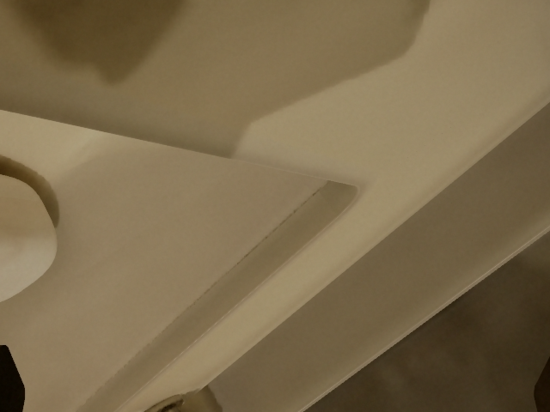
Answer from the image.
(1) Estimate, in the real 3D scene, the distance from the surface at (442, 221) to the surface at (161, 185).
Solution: 19.5 cm
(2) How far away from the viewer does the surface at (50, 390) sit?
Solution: 40.9 cm
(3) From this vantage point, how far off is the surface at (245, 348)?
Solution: 47.4 cm
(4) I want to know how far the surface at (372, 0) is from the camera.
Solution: 16.2 cm
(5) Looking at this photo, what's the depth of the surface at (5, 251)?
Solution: 32.2 cm
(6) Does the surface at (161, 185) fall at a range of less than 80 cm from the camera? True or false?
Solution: true
